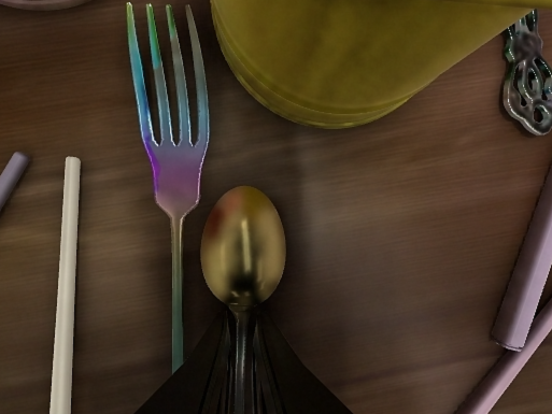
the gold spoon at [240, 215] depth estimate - 8.3 cm.
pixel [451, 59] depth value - 6.0 cm.
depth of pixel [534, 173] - 10.9 cm.
